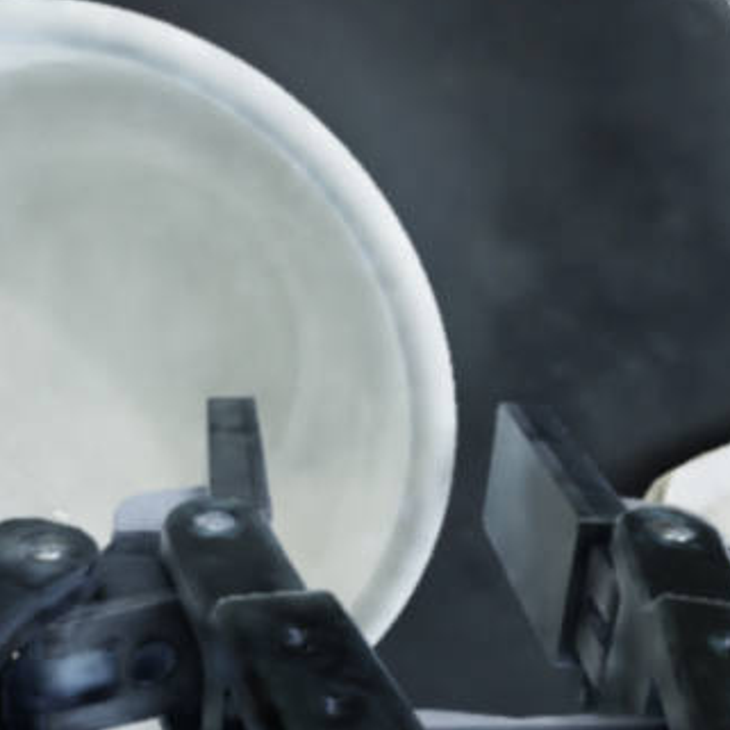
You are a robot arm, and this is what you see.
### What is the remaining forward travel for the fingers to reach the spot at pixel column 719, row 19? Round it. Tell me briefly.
Estimated 0.05 m.

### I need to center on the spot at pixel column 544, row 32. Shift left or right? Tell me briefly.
My answer: right.

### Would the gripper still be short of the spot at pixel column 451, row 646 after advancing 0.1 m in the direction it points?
No

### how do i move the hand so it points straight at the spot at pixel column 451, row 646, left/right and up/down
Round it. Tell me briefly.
Move the gripper 0.03 m to the right and 0.08 m down.

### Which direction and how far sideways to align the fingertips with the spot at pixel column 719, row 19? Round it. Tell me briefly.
Close to 0.07 m to the right.

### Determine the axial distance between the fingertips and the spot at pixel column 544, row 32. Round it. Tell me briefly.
0.06 m in the pointing direction.

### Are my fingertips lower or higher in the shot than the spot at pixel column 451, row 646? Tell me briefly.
In the shot, the fingertips appear higher than the spot at pixel column 451, row 646.

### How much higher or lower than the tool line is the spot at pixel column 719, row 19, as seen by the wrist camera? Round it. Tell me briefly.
0.06 m up relative to the gripper axis.

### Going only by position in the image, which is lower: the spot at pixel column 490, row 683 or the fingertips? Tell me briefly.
In the image, the spot at pixel column 490, row 683 appears lower than the fingertips.

